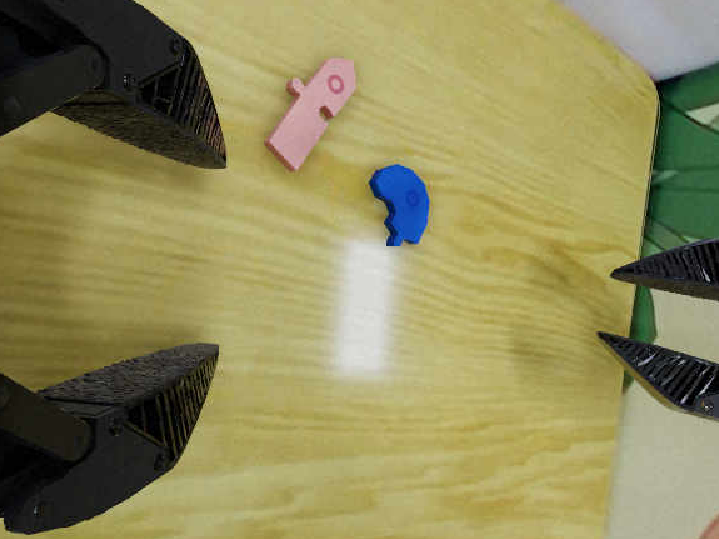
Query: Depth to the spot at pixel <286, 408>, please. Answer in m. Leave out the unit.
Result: 0.27
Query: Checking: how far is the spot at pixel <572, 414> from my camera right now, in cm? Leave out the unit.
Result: 41
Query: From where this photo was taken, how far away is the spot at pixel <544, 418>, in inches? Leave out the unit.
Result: 15
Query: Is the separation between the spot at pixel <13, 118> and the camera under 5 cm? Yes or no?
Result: no
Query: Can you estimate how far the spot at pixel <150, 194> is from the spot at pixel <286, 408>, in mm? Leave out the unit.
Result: 125
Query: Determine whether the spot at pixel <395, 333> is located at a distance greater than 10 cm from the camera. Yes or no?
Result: yes
